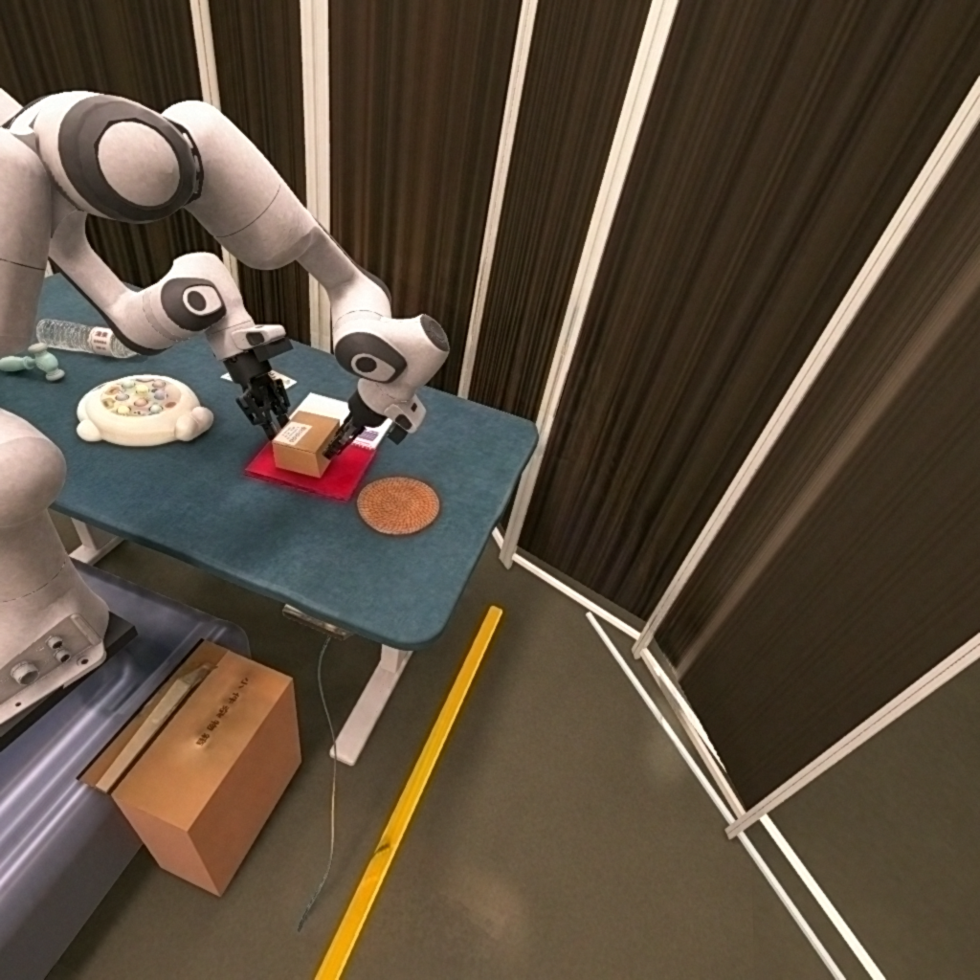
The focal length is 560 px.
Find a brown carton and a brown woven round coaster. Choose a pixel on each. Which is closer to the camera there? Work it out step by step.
Brown carton: at (189, 810), depth ~ 94.0 cm
Brown woven round coaster: at (389, 511), depth ~ 107.9 cm
Depths: 94.0 < 107.9
Closer: brown carton
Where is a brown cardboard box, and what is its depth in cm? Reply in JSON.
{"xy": [312, 434], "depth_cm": 108.4}
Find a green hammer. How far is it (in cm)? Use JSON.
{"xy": [38, 349], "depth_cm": 115.1}
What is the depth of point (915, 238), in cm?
93.7
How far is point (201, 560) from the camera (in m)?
0.930
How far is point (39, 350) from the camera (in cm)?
115.2
